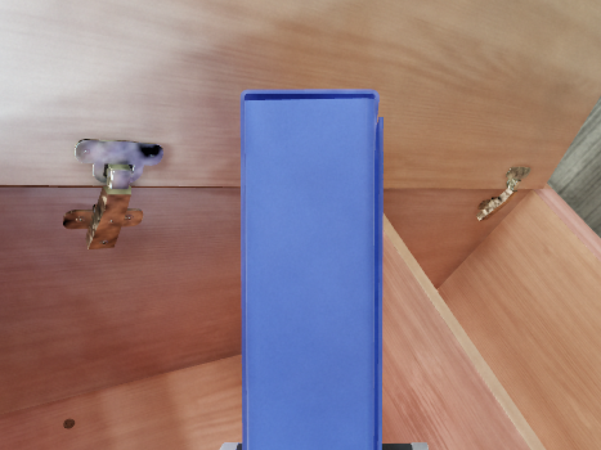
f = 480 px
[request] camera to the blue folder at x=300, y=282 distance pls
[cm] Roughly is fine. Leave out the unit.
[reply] 13
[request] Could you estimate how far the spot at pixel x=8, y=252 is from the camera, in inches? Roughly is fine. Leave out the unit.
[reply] 17
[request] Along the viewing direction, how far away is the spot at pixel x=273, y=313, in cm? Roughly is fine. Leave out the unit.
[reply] 13
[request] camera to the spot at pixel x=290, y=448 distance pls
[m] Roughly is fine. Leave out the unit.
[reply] 0.13
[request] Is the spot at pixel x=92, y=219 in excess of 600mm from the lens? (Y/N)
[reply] N.
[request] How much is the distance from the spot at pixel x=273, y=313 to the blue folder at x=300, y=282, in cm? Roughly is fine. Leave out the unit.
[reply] 1
